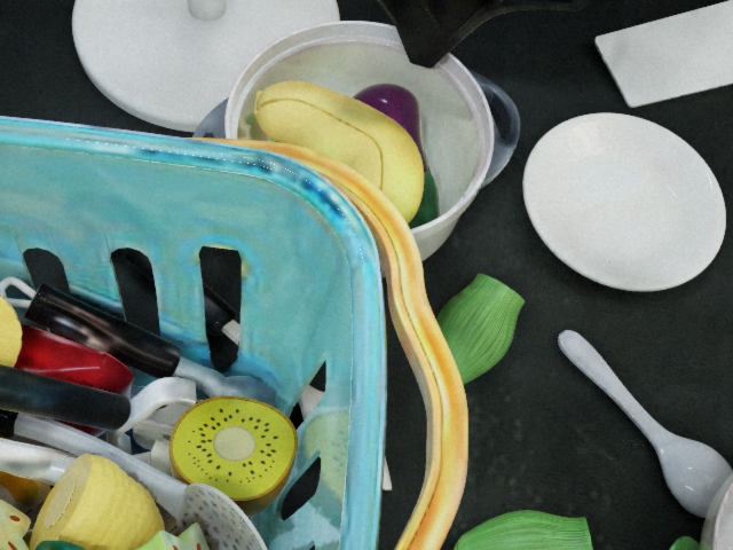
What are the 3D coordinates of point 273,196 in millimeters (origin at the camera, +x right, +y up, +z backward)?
(-30, 25, -273)

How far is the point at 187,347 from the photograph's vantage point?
0.350 metres

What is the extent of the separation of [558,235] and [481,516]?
0.137 meters

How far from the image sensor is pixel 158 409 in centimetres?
32.3

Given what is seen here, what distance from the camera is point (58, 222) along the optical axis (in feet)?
0.957

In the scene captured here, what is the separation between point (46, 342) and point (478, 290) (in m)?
0.187

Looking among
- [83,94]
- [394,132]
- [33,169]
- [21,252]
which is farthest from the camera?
[83,94]

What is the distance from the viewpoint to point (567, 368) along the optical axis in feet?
1.277

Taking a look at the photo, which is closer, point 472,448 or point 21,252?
point 21,252

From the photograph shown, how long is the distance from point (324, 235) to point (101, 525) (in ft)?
0.380

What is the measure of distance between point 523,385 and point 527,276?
0.055 metres

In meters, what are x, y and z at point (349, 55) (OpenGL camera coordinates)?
(-0.008, 0.104, -0.409)

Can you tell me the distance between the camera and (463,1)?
34.5 centimetres

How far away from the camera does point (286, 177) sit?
0.266 metres

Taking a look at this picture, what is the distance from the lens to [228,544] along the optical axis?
0.291 m

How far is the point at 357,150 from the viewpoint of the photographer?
36.0cm

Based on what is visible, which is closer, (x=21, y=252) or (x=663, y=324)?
(x=21, y=252)
